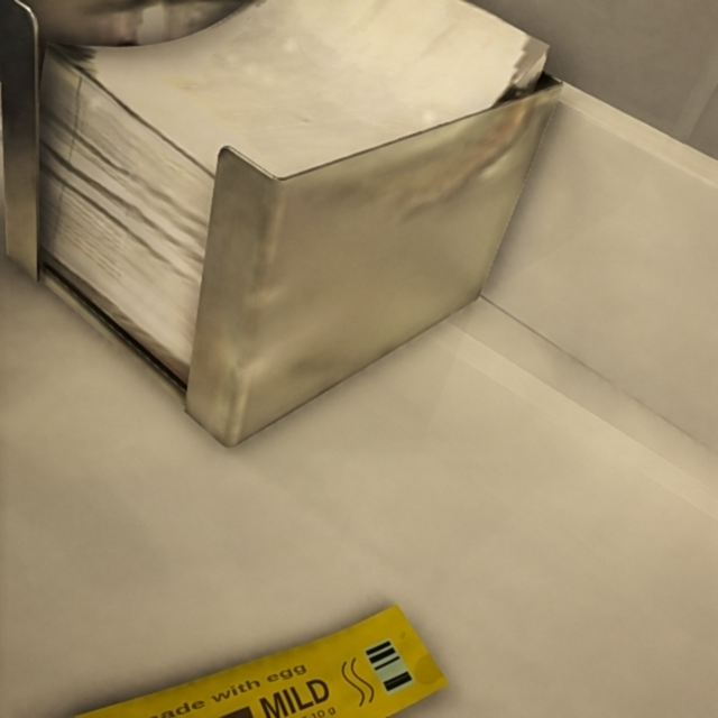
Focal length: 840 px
Guess how far the metal napkin holder at (358, 295) is from the lens. In centimeters, please. No need to be exact. Answer in JSON. Answer: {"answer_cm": 30}
What depth would a depth sensor at the camera report for pixel (35, 1) in centimeters? No need to be exact. Answer in JSON. Answer: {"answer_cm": 30}
How far is pixel (35, 1) to the metal napkin holder at (358, 295) in centimeters? No need to be exact. Answer in JSON. Answer: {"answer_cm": 15}
So how far away from us is pixel (294, 290) in this picture in centimeters? No need to be exact. Answer in JSON. Answer: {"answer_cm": 27}
Find the depth of pixel (331, 266). In centimeters, please. No need to be exact. Answer in JSON. Answer: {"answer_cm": 28}
I want to know how far pixel (61, 187) is from the camera. In centimeters, please. No need to be exact. Answer in JSON. Answer: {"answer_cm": 32}
Of pixel (145, 178) and pixel (218, 1), which is a longer way from the camera? Answer in JSON. Answer: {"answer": "pixel (218, 1)"}
